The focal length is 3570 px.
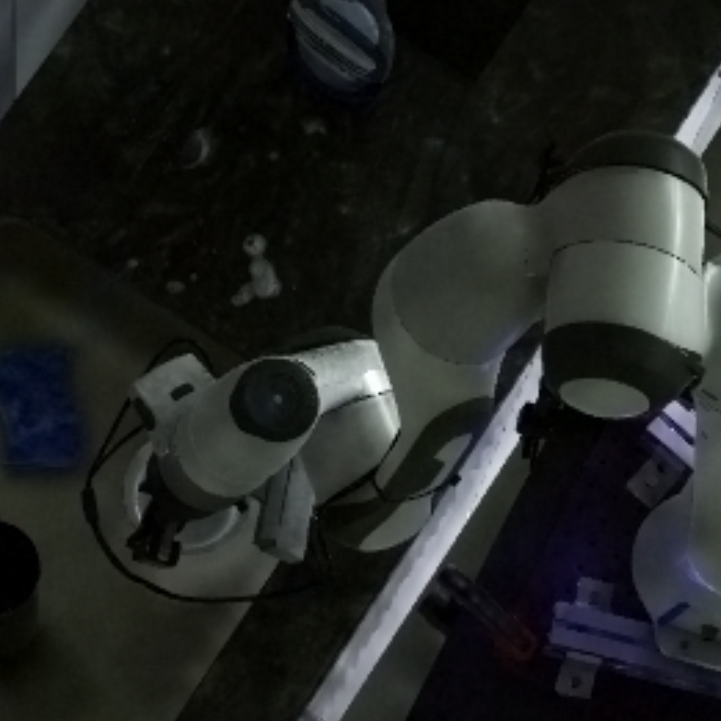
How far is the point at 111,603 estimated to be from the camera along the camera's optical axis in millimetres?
3246

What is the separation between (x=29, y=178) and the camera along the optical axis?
126.67 inches

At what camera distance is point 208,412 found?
2.874 m

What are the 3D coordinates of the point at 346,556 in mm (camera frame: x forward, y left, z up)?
(3129, 12, -172)

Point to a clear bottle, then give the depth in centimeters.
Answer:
(360, 42), 312.1 centimeters

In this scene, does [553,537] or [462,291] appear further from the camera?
[553,537]

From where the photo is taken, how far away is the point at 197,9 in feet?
10.783

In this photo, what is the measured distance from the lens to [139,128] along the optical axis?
3243 mm

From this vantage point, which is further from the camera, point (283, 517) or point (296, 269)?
point (296, 269)

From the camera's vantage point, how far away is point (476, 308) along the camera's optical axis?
8.644 ft

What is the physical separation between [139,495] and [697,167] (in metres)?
0.813

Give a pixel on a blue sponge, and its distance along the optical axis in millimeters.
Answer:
[15, 382], 3284 millimeters

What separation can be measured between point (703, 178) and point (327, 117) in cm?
68.5

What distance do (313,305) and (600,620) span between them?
382 mm

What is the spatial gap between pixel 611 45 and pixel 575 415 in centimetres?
34.4

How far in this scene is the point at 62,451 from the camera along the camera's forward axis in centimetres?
327.0

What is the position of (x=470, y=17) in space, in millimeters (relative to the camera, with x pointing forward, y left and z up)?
(3642, -112, 348)

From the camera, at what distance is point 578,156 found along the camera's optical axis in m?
2.653

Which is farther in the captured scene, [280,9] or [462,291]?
[280,9]
